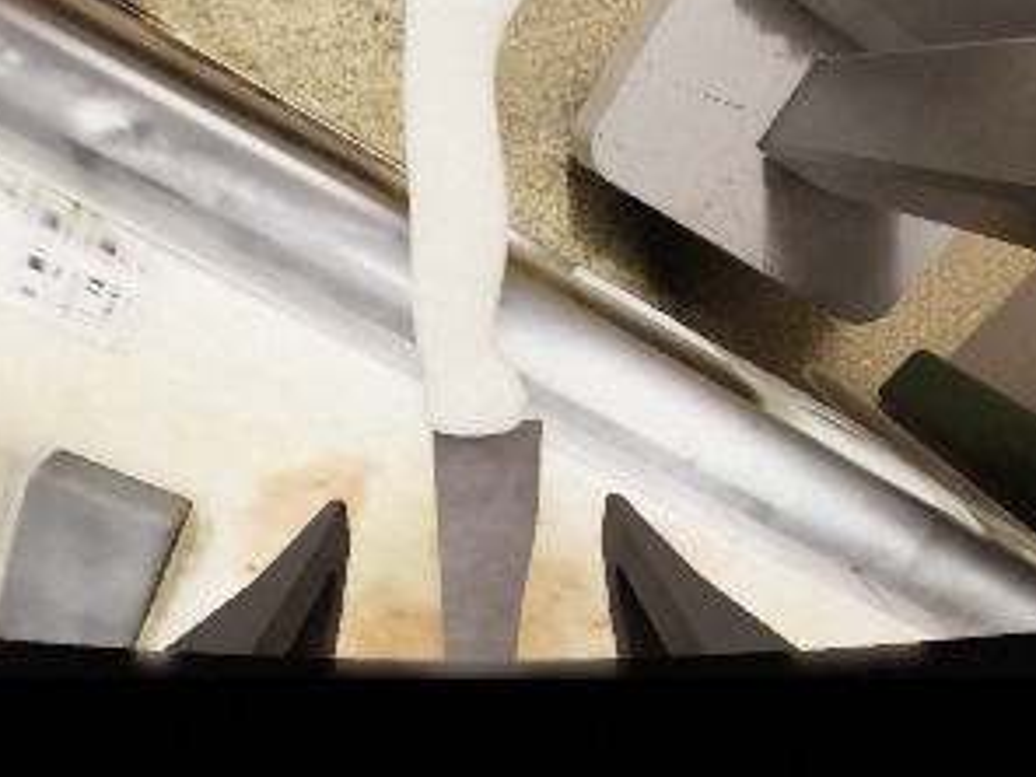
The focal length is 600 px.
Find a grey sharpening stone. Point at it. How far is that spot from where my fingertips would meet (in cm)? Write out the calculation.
Where the fingertips would meet: at (474, 518), depth ≈ 13.5 cm
Grey sharpening stone: at (96, 558), depth ≈ 20.5 cm
Forward = object depth − fingertip depth = 20.5 − 13.5 = 7.0 cm
Right of the fingertips ≈ -12.9 cm
Down from the fingertips ≈ 3.3 cm
Total distance = √(forward² + right² + down²) = √(7.0² + (-12.9)² + 3.3²) = 15.0 cm
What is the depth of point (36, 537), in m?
0.202
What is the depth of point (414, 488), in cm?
21.4
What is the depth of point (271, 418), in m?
0.202
